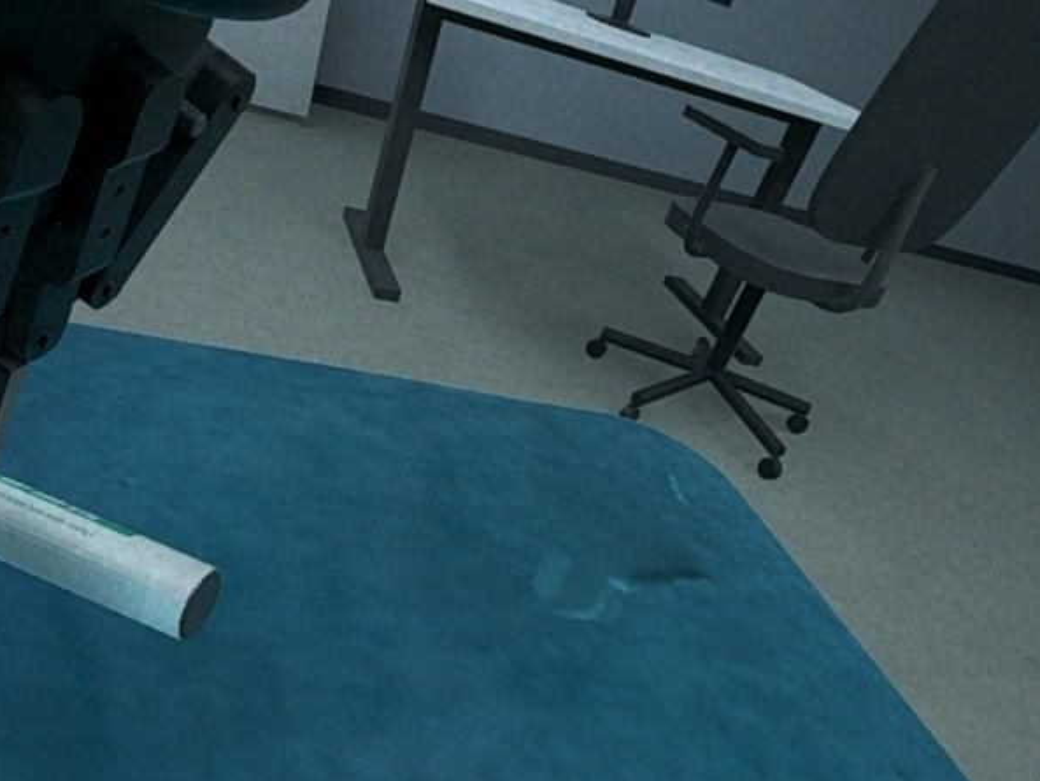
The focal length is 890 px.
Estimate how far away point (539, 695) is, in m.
0.291
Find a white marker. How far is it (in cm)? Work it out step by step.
Pixel: (97, 558)
Edge pixels: (51, 582), (82, 510)
Apparent size = √((82 − 51)² + (582 − 510)²) = 78 px
True size ≈ 1.6 cm
Depth = focal length × true size / apparent size = 890 × 1.6 / 78 = 18.3 cm
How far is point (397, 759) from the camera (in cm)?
25.4
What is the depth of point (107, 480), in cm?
31.6
